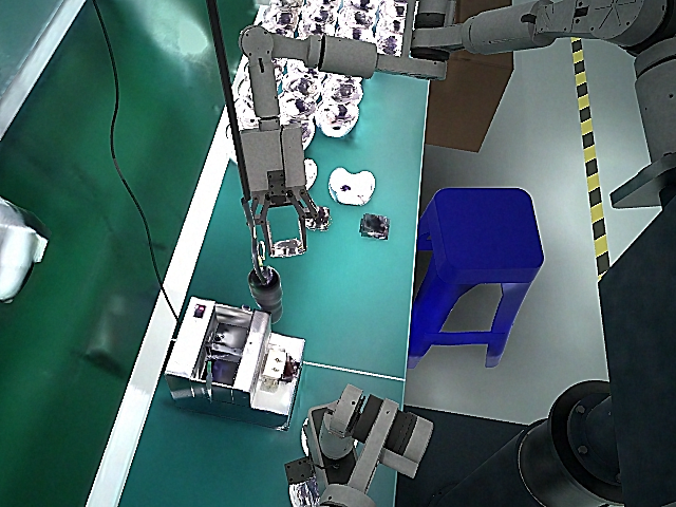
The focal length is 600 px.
### Of pixel (400, 480) and the black electric screwdriver at pixel (264, 298), which one is farther from the camera?
pixel (400, 480)

### dist the screw feeder machine at pixel (213, 331) to the wired component at pixel (296, 245) in centimetres?
19.4

### Who is nearer to the camera, the blue stool at pixel (496, 231) or pixel (251, 374)?
pixel (251, 374)

### Estimate the true distance between the white rounded shell at pixel (340, 125) and the blue stool at pixel (496, 231). Measure in centimetres.
54.4

